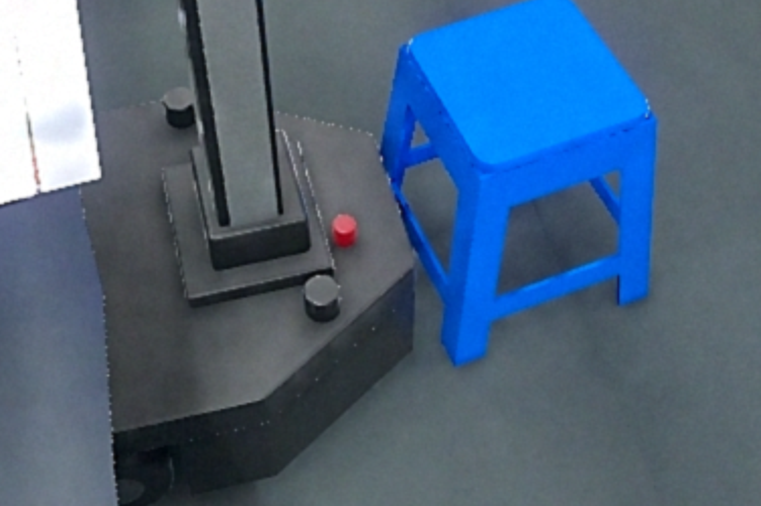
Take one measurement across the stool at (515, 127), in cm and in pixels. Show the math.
True size ≈ 46.9 cm
Opposite edges: (479, 16), (568, 291)
Apparent size = √((568 - 479)² + (291 - 16)²) = 289 px
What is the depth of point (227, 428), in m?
1.783
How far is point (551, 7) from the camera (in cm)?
198.7
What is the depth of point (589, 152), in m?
1.844
